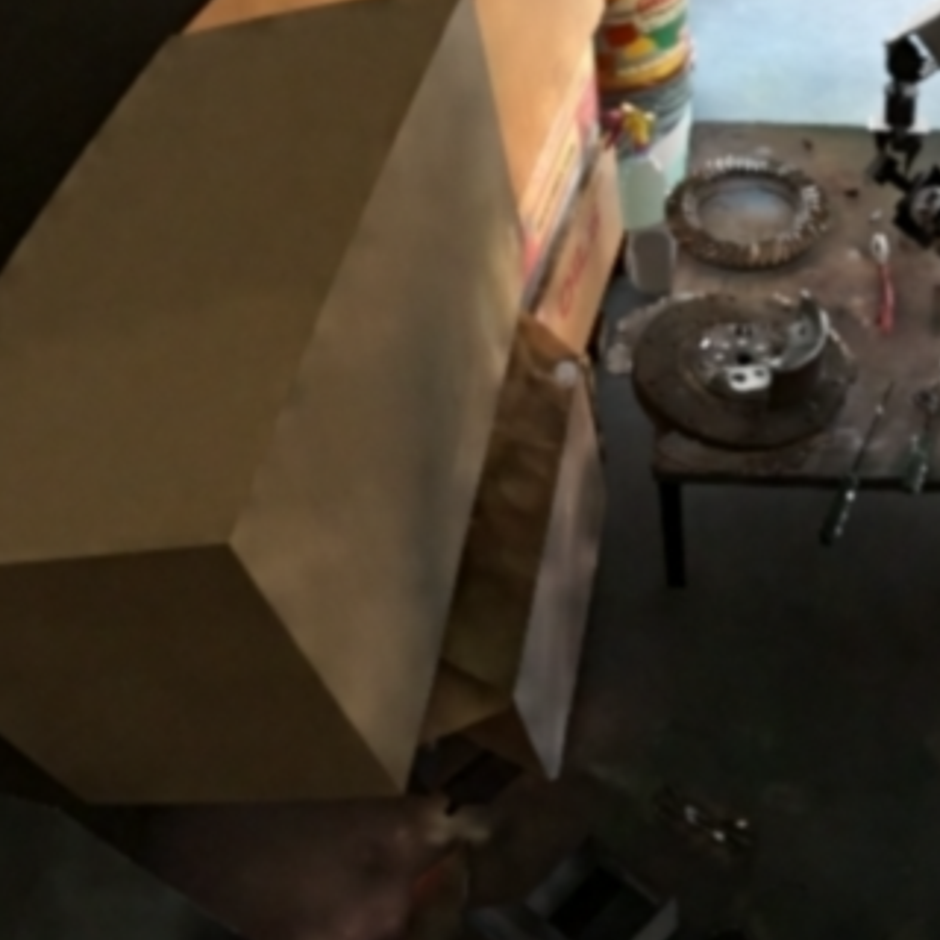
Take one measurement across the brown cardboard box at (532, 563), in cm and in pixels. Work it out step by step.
Physical size ≈ 50.3 cm
Edge pixels: (489, 748), (582, 352)
Size in the image = √((582 - 489)² + (748 - 352)²) = 407 px
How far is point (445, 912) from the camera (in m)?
1.45
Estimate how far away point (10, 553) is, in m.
0.65
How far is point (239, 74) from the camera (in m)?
1.00
